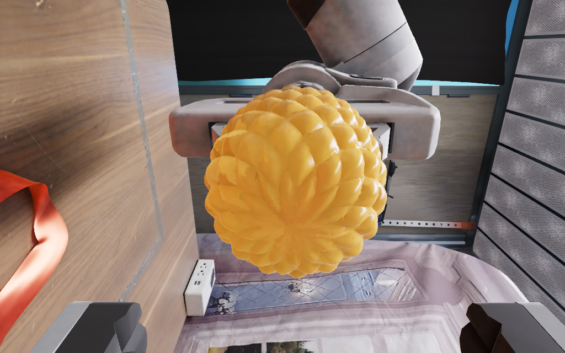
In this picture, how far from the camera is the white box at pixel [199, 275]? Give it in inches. Maybe 34 in.
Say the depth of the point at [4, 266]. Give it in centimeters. 30 cm, roughly.
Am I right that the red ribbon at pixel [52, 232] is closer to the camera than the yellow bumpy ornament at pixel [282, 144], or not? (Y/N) N
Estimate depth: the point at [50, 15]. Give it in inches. Roughly 14 in from the viewpoint.
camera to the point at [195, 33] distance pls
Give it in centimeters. Its depth is about 177 cm.
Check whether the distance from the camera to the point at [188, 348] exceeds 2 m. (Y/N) N
